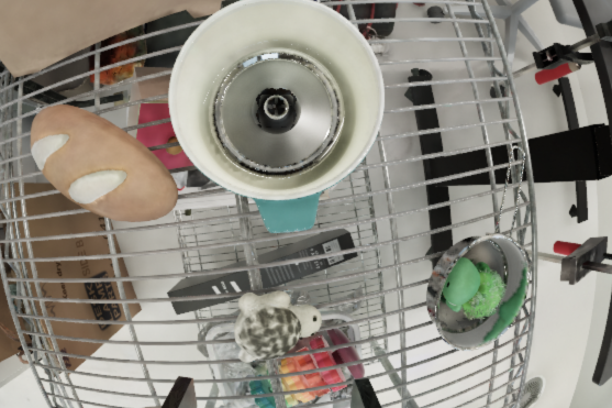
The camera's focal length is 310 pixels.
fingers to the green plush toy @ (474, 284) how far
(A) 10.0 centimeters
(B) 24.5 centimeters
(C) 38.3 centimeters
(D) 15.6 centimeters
(D) 15.6 centimeters
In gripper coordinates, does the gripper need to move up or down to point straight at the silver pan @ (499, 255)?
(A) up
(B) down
(A) up
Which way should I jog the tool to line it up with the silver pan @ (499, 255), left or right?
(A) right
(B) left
(A) right
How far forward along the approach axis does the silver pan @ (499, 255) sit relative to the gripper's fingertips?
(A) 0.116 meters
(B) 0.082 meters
(B) 0.082 meters
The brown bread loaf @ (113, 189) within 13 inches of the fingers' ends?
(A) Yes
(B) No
(A) Yes
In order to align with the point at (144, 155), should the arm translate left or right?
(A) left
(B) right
(A) left
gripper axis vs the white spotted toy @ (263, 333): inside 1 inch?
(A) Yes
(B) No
(A) Yes
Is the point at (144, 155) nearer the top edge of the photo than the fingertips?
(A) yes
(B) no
(A) yes
